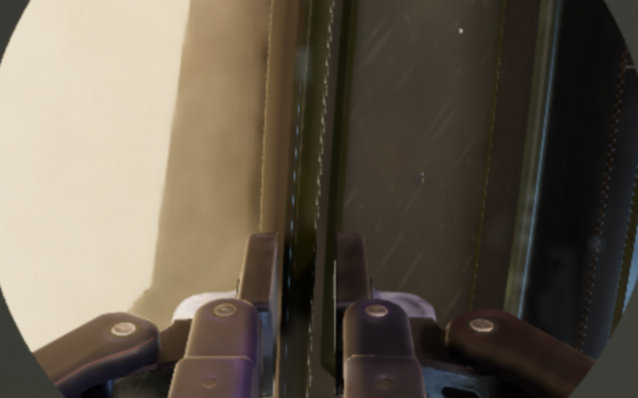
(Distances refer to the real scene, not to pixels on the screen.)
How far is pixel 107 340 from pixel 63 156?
61mm

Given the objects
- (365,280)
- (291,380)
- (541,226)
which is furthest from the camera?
(541,226)

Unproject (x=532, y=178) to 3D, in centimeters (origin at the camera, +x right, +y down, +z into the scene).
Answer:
(7.7, -0.7, 29.4)

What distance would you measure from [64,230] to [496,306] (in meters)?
0.17

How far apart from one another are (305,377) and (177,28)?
0.09 meters

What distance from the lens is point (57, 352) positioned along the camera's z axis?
13.6 centimetres

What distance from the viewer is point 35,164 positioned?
0.18 meters

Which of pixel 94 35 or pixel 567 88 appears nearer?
pixel 94 35

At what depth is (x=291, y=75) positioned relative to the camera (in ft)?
0.65

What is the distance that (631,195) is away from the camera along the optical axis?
273mm

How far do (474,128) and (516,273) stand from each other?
66 mm

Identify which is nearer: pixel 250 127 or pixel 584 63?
pixel 250 127

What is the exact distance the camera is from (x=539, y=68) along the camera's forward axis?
0.28 m

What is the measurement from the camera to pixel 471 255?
28.2 centimetres

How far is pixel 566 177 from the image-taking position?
287 millimetres

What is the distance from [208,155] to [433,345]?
0.322ft

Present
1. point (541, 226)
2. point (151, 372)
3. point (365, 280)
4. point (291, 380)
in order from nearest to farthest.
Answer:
point (151, 372)
point (365, 280)
point (291, 380)
point (541, 226)

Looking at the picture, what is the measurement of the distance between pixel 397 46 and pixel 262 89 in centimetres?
4.2

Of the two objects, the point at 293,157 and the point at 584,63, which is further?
the point at 584,63

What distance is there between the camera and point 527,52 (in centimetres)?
27.8

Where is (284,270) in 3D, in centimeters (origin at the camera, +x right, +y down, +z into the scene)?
(-0.8, 1.6, 18.5)

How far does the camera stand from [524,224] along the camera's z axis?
298mm

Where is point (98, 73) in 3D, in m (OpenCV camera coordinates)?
(-0.050, -0.028, 0.185)
